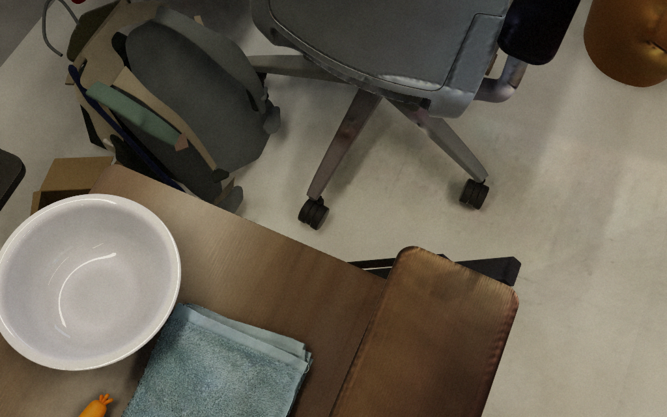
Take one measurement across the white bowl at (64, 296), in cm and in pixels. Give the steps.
True span ~ 20.8 cm
Edge pixels: (90, 194), (90, 369)
Span in pixels = 369 - 194 = 175 px
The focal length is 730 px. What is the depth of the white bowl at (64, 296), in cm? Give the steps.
Depth = focal length * true span / span in pixels = 730 * 20.8 / 175 = 86.8 cm
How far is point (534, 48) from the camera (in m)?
1.17
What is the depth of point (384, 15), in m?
1.19
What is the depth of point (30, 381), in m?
0.84
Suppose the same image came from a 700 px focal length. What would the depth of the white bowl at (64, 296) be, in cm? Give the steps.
Depth = focal length * true span / span in pixels = 700 * 20.8 / 175 = 83.2 cm
